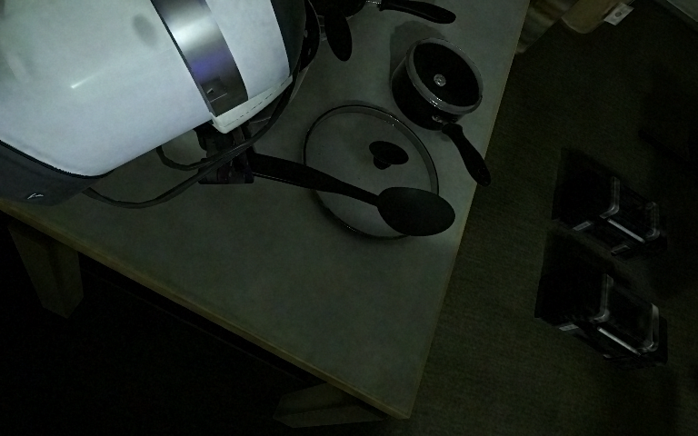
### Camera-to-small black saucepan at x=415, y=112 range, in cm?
81.2

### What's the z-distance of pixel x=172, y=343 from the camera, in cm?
96.8

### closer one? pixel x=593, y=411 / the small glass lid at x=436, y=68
small glass lid at x=436, y=68

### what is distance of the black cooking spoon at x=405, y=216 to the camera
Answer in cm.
60.0

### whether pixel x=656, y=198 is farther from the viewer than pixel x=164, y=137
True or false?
True.

